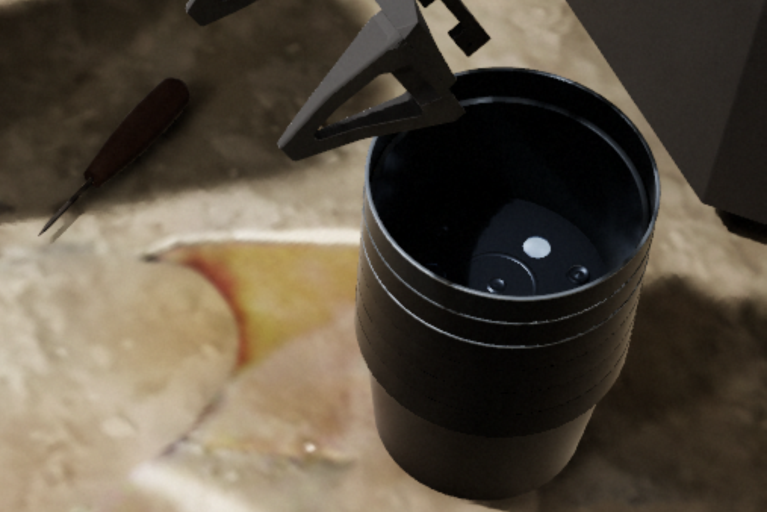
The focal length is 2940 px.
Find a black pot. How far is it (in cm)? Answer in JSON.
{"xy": [484, 212], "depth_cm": 151.2}
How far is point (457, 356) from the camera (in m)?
1.419
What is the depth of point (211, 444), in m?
1.554
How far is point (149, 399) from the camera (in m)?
1.569
